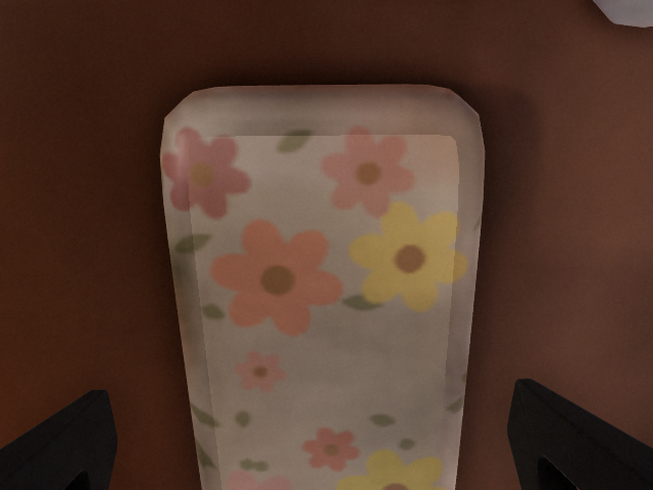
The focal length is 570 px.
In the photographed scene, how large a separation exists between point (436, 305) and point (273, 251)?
1.26 inches

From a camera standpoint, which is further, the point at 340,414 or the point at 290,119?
the point at 340,414

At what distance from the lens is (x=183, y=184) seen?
9.7 cm

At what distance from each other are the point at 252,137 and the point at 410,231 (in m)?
0.032

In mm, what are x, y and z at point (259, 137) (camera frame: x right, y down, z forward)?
(-11, -18, 94)

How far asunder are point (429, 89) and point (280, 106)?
0.088ft

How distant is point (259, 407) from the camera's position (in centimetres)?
11.6

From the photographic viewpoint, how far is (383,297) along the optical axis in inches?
4.20

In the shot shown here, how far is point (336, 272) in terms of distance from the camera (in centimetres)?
10.4

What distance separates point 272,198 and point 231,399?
0.142 ft

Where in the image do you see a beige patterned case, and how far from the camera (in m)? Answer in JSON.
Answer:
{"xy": [275, 241], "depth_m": 0.102}

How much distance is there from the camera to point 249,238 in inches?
3.99

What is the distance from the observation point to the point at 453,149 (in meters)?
0.096

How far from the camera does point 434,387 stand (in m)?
0.115

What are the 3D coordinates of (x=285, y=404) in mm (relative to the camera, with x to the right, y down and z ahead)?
(-8, 32, 116)

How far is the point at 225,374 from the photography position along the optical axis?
11.3cm
